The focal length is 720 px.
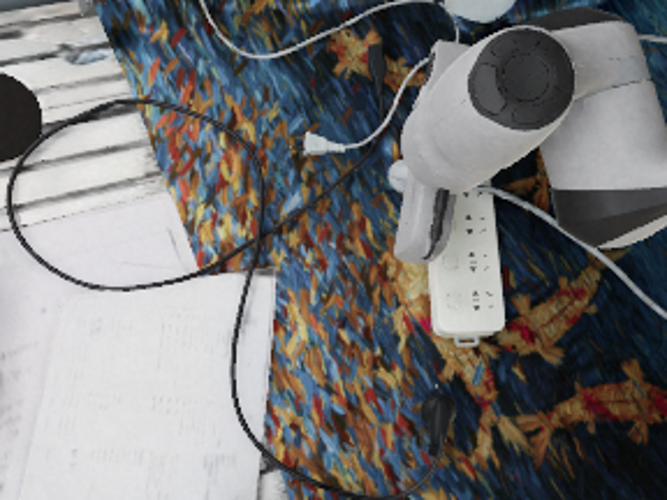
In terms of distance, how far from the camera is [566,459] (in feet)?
2.389

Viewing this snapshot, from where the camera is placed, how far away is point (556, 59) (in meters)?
0.481

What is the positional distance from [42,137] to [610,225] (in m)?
0.559

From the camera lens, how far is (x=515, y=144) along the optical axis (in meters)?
0.497

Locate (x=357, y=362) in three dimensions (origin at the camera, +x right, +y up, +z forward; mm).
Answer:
(26, -116, 735)

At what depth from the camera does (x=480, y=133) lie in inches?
19.57

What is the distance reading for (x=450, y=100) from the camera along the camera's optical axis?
510 mm

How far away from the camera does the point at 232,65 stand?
824 mm

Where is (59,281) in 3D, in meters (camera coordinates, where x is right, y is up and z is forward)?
(-0.262, -0.032, 0.721)

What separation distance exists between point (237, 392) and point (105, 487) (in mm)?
144

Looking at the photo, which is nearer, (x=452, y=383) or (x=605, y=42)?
(x=605, y=42)

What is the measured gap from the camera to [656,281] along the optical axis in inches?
31.68

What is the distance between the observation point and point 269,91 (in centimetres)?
82.0

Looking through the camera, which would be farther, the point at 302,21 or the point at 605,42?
the point at 302,21

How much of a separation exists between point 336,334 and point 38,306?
0.941 feet

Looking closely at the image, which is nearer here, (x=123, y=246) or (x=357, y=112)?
(x=123, y=246)

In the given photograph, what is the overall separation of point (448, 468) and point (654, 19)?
0.632 meters
